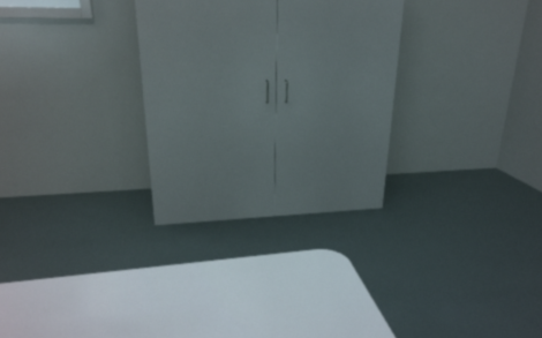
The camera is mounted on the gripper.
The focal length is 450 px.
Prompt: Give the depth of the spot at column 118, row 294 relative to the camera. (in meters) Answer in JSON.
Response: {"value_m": 0.461}

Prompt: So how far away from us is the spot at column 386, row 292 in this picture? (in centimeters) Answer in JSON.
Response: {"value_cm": 170.7}

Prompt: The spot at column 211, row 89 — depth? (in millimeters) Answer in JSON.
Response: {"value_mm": 2027}

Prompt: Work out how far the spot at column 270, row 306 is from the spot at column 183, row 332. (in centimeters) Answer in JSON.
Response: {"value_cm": 8.7}

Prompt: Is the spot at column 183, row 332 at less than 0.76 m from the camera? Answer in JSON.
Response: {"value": true}

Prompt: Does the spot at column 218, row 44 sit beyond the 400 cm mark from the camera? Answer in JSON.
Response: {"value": false}

